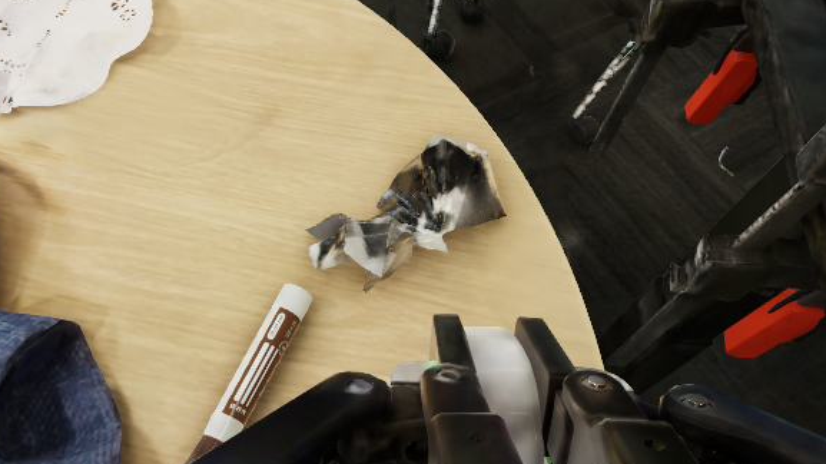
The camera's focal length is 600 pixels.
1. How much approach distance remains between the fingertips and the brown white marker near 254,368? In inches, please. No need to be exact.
About 5 in.
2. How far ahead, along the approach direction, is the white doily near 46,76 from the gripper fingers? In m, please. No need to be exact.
About 0.28 m.
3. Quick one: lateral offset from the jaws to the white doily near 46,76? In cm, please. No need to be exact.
Left by 26 cm.
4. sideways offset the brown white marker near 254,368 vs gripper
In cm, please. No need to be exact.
Left by 10 cm.
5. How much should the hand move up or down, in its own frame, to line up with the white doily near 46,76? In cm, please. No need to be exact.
Up by 8 cm.
